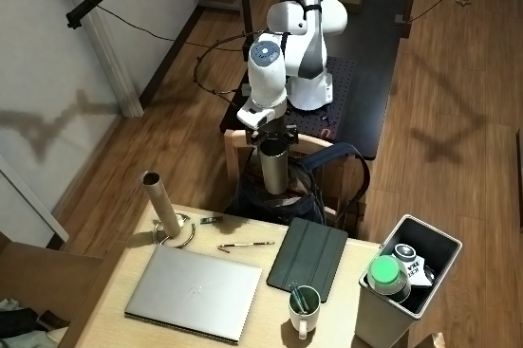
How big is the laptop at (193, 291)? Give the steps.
Physical size: about 34.6 cm
Endpoints: (140, 277), (250, 306)
Apparent size = sqrt((250 - 140)^2 + (306 - 277)^2) = 114 px
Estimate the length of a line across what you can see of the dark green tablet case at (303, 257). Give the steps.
Physical size: about 18.9 cm
Endpoints: (279, 249), (336, 268)
Apparent size = sqrt((336 - 279)^2 + (268 - 249)^2) = 60 px
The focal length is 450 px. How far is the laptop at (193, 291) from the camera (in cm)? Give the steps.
Depth = focal length * physical size / apparent size = 450 * 34.6 / 114 = 136.6 cm
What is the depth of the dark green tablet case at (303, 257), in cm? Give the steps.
Depth = focal length * physical size / apparent size = 450 * 18.9 / 60 = 141.8 cm
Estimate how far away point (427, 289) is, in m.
1.086
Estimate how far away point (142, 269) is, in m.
1.393
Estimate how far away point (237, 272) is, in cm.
136.4
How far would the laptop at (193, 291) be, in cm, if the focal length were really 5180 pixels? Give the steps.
Depth = focal length * physical size / apparent size = 5180 * 34.6 / 114 = 1572.2 cm
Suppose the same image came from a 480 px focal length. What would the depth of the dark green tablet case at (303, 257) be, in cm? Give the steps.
Depth = focal length * physical size / apparent size = 480 * 18.9 / 60 = 151.2 cm
